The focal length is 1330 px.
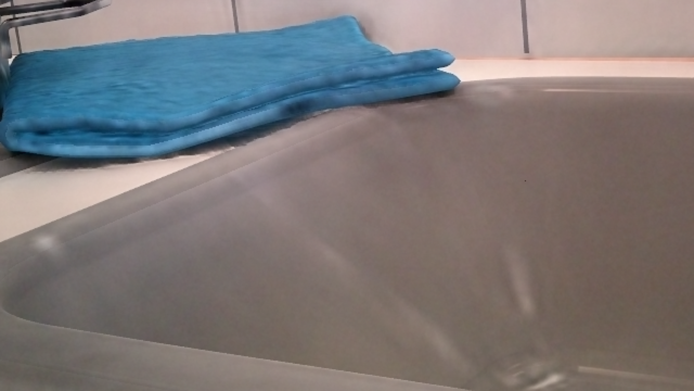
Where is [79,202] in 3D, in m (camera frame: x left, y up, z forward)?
(0.053, -0.001, 0.261)

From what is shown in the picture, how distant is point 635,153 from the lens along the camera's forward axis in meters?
0.299

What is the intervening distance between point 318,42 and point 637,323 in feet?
0.404

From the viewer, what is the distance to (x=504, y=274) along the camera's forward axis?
31.6 cm

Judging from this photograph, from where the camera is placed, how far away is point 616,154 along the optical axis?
30.1 cm

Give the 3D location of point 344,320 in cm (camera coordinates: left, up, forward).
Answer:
(0.1, -2.6, 27.3)

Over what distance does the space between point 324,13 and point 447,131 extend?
106mm

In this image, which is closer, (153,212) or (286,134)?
(153,212)

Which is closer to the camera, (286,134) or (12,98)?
(286,134)

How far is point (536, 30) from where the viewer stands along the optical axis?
369mm

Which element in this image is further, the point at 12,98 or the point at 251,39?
the point at 251,39

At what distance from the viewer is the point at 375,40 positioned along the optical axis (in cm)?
39.7

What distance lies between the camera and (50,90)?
0.318 meters

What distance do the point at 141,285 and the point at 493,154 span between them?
11.1cm

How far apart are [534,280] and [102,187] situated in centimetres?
10.7

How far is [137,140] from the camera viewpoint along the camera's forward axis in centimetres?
29.1

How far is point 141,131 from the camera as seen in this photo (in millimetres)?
296
